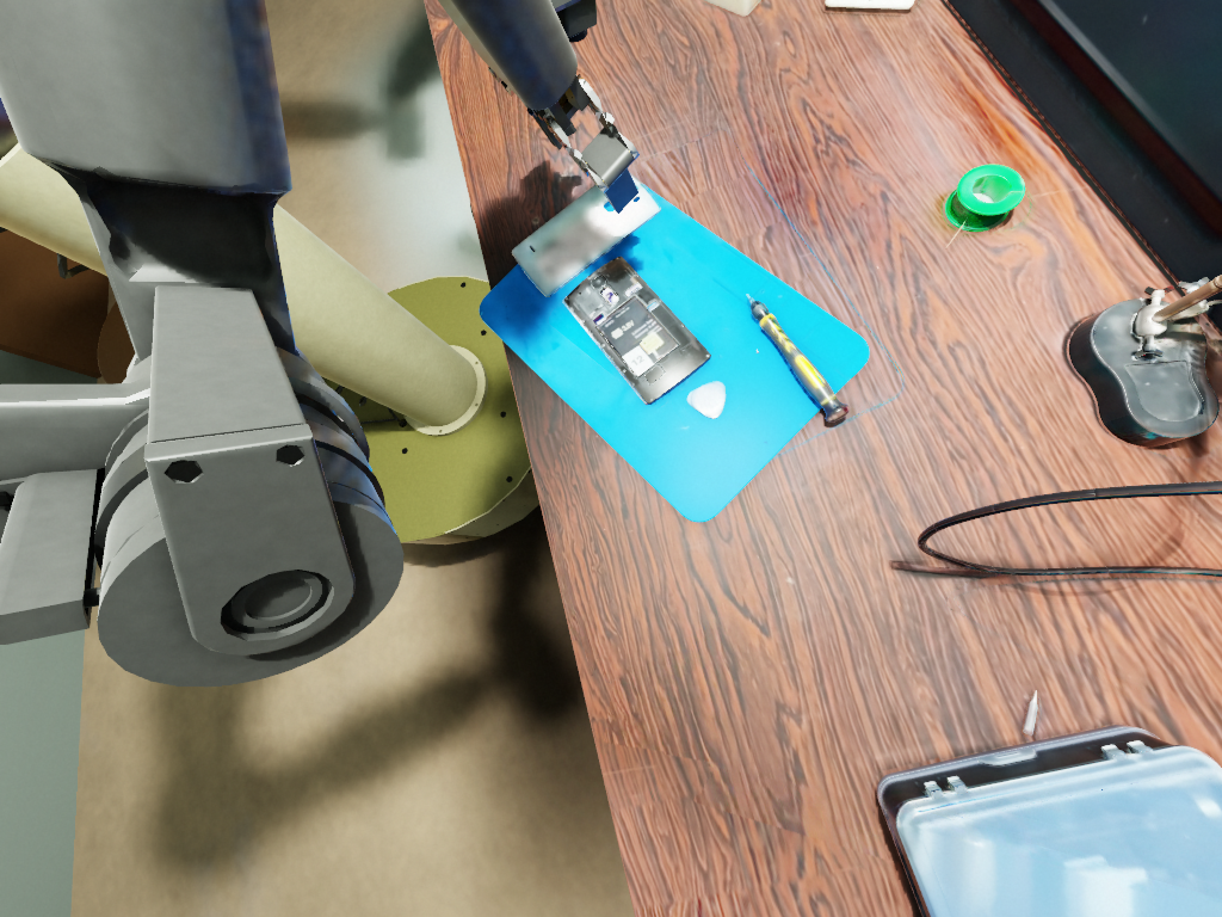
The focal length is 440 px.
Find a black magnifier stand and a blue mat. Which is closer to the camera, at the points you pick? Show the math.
Black magnifier stand: pixel (1150, 373), depth ≈ 29.7 cm
Blue mat: pixel (685, 274), depth ≈ 40.1 cm
Compare the depths: 29.7 < 40.1
Closer to the camera: black magnifier stand
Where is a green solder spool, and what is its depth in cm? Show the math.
Location: (998, 186)
Edge pixels: (966, 172), (990, 229)
Span in the image = √((990 - 966)² + (229 - 172)²) = 62 px
Real span ≈ 4.8 cm
Depth = focal length × real span / span in the image = 440 × 4.8 / 62 = 34.1 cm
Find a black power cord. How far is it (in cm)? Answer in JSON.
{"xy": [1156, 491], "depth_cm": 17.0}
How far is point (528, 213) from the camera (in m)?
0.455
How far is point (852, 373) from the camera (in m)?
0.353
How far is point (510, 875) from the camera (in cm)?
100.0
